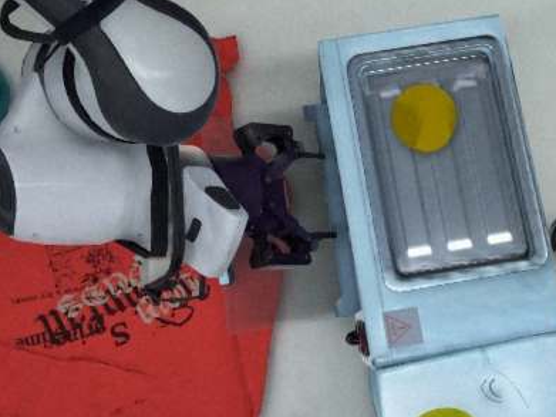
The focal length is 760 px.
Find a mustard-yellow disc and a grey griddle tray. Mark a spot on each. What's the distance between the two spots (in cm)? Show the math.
Mustard-yellow disc: at (423, 130), depth ≈ 72.3 cm
Grey griddle tray: at (423, 195), depth ≈ 71.7 cm
Offset in the image plane ≈ 6.2 cm
Depth offset = 72.3 - 71.7 = 0.6 cm
Total distance = √(offset in the image plane² + depth offset²) = √(6.2² + 0.6²) = 6.2 cm
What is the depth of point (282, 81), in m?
0.941
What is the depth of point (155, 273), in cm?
71.3
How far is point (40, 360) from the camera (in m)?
0.864
